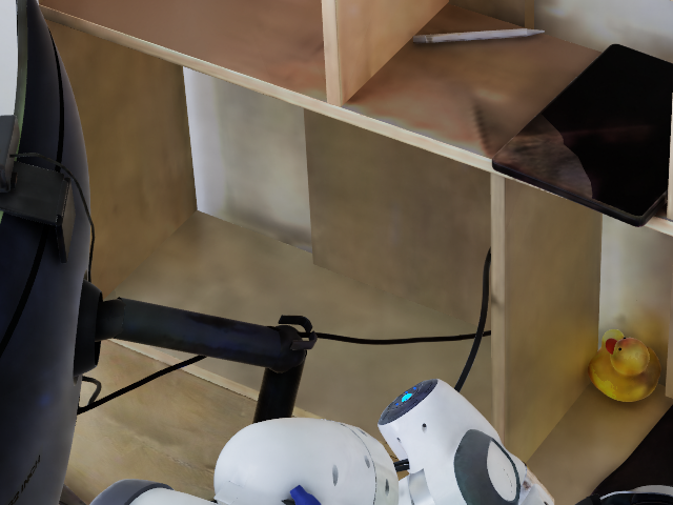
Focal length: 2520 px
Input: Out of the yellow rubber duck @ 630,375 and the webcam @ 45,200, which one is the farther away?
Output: the yellow rubber duck
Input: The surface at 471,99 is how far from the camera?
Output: 8.7 ft
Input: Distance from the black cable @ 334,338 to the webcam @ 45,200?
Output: 1.3 ft
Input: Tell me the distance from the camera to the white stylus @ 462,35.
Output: 9.0 ft
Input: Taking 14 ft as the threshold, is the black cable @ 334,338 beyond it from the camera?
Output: no
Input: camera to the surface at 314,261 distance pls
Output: 10.5 ft
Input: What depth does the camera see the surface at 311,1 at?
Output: 9.2 ft
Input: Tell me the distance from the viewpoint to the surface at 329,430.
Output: 6.6 ft
